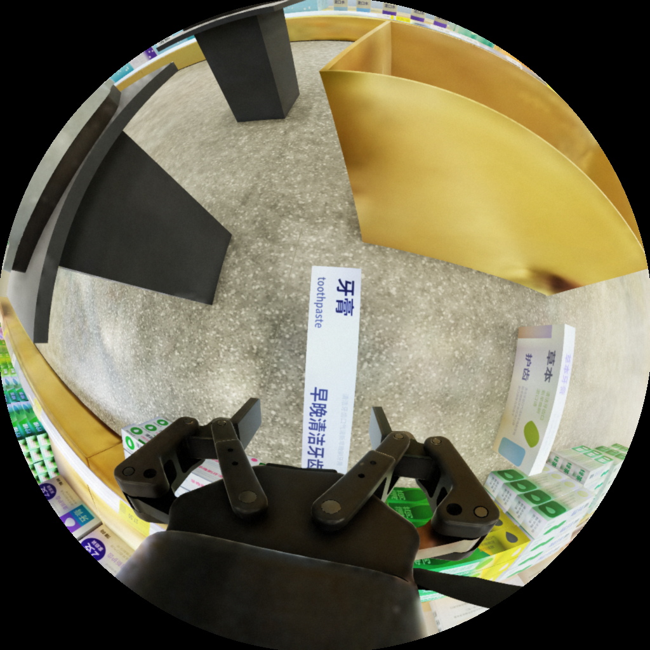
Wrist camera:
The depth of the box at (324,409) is 8.4 inches.
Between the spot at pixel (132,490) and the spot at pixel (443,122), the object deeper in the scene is the spot at pixel (443,122).
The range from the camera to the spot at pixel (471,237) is 9.6 inches.
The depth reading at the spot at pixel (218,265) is 13.5 inches.
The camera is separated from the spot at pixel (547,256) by 8.0 inches.
